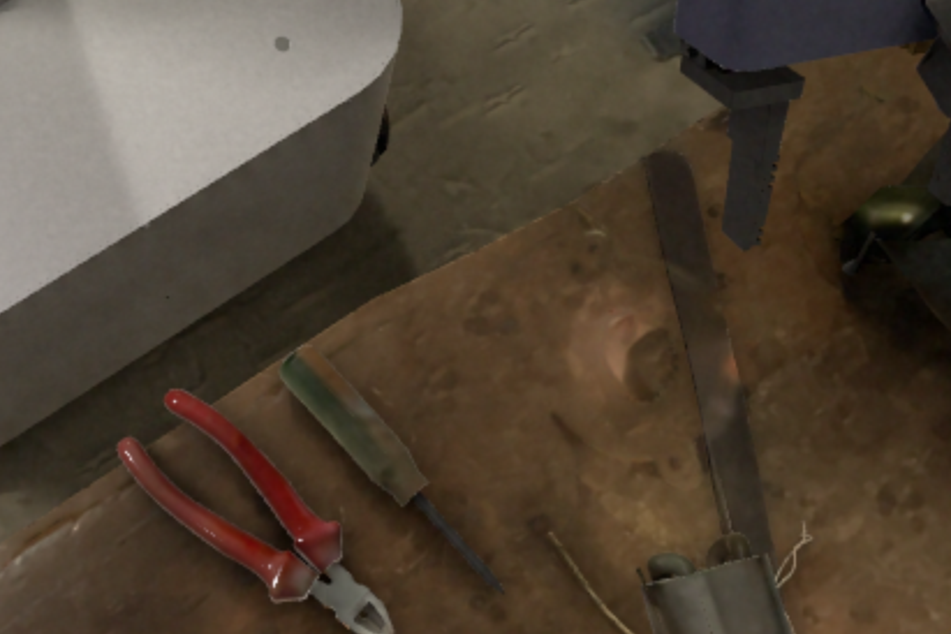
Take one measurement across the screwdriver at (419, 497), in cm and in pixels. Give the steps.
Real size ~ 16.6 cm
Edge pixels: (290, 354), (504, 590)
Size in pixels = sqrt((504 - 290)**2 + (590 - 354)**2) = 319 px
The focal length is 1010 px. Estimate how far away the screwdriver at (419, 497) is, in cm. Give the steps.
Depth = focal length * real size / size in pixels = 1010 * 16.6 / 319 = 52.6 cm
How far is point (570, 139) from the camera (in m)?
1.117
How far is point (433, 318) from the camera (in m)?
0.566
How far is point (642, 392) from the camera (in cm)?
56.8
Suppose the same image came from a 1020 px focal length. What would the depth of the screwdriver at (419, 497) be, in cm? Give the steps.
Depth = focal length * real size / size in pixels = 1020 * 16.6 / 319 = 53.1 cm
